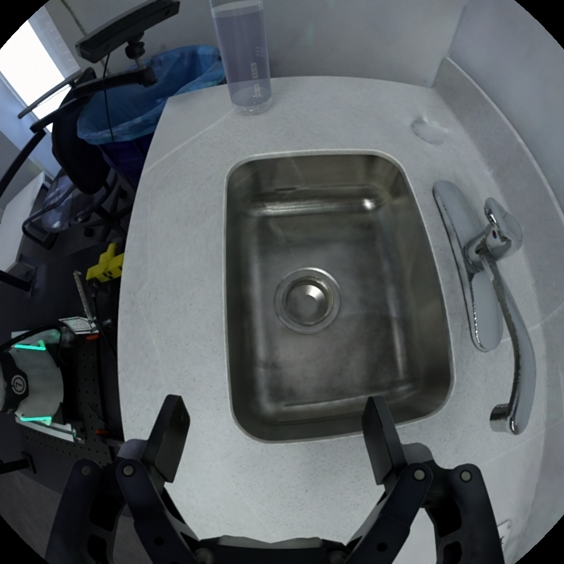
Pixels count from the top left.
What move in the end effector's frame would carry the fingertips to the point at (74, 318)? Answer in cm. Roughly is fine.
Left: 38 cm / down: 10 cm / forward: 21 cm.
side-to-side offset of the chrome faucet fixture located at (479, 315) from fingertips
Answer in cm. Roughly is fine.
Right: 25 cm.
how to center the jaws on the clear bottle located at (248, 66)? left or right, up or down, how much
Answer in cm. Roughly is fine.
Left: 5 cm / up: 28 cm.
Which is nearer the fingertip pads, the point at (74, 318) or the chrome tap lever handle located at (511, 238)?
The chrome tap lever handle located at (511, 238).
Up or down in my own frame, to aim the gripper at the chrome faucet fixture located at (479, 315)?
Down.
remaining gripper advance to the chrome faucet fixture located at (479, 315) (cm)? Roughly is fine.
12 cm.
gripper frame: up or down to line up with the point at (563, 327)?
Down.
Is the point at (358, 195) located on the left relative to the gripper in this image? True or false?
False.
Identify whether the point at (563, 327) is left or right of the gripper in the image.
Right.
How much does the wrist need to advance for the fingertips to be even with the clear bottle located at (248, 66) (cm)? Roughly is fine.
29 cm.
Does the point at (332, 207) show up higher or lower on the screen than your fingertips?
Higher.
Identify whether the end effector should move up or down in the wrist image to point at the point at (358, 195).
Up.
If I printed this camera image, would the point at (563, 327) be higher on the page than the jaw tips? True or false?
True.
